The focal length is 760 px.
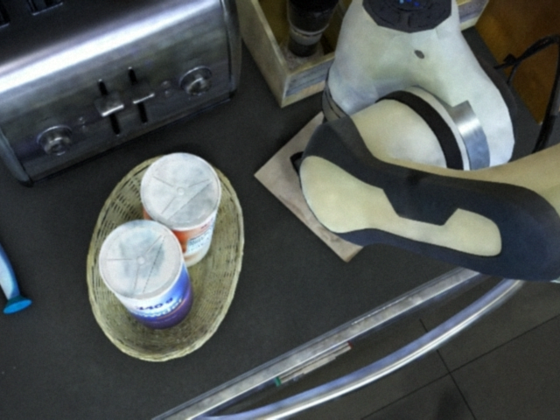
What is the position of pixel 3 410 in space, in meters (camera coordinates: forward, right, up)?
(0.825, -0.301, -0.219)

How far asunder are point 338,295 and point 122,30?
38.6 centimetres

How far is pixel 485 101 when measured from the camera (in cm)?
58.6

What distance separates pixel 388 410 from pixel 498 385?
264 mm

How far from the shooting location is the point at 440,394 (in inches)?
67.97

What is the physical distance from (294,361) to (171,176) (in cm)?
30.8

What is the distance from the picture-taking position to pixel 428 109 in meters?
0.577

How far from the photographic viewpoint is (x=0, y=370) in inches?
33.00

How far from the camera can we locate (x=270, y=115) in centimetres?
96.7

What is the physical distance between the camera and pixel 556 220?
418mm

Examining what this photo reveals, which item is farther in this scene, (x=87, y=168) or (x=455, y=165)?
(x=87, y=168)

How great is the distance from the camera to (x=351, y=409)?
5.572ft

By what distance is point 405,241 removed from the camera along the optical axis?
1.726 ft

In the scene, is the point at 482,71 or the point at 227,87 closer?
the point at 482,71

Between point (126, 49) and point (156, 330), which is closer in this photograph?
point (126, 49)

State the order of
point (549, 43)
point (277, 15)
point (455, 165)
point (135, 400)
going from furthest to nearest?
point (277, 15) → point (135, 400) → point (549, 43) → point (455, 165)

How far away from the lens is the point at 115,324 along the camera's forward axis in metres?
0.826

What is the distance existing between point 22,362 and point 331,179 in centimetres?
46.8

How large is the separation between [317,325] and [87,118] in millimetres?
351

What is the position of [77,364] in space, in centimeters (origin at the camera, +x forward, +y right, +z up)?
(84.8, -22.7, -17.3)

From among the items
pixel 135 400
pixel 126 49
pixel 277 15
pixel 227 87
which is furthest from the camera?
pixel 277 15

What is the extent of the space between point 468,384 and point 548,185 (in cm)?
140.7

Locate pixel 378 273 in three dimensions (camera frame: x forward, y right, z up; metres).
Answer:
(0.912, 0.118, -0.076)
